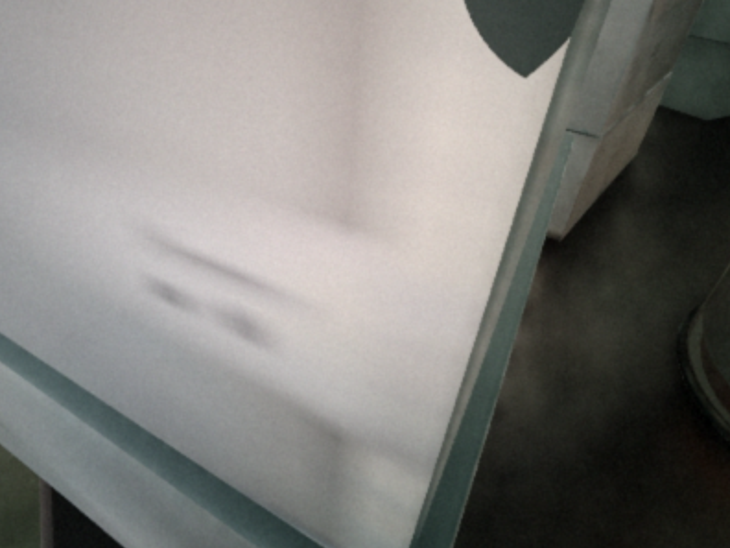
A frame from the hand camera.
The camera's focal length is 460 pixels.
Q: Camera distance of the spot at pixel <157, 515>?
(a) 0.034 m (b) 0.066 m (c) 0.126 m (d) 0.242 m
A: (b) 0.066 m
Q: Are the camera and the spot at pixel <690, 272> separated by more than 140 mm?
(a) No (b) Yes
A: (b) Yes
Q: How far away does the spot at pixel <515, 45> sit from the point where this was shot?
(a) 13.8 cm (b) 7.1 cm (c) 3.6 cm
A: (a) 13.8 cm
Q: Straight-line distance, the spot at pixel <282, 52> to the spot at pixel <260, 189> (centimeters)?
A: 0.7 cm.
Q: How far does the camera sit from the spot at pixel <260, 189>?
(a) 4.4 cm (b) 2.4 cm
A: (b) 2.4 cm
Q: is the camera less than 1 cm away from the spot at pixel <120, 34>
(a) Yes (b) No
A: (b) No
